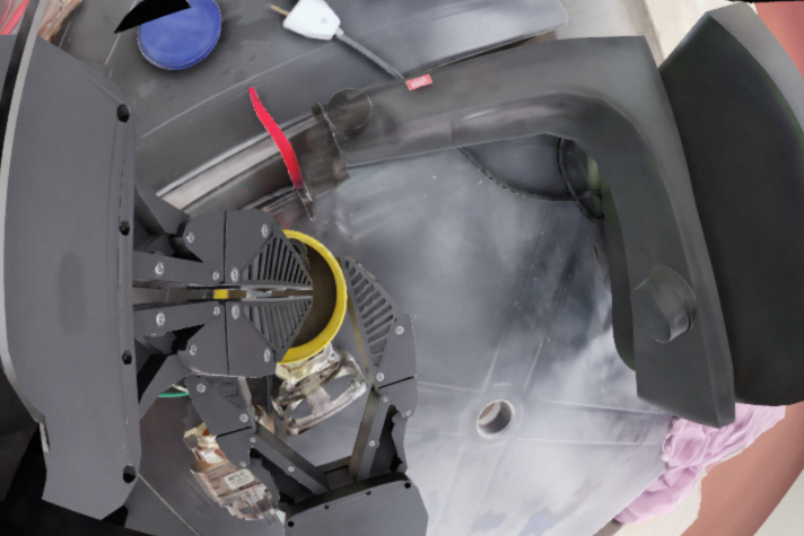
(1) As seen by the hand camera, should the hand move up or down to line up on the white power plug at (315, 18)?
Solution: Up.
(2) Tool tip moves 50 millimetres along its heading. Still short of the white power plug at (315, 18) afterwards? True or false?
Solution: True.
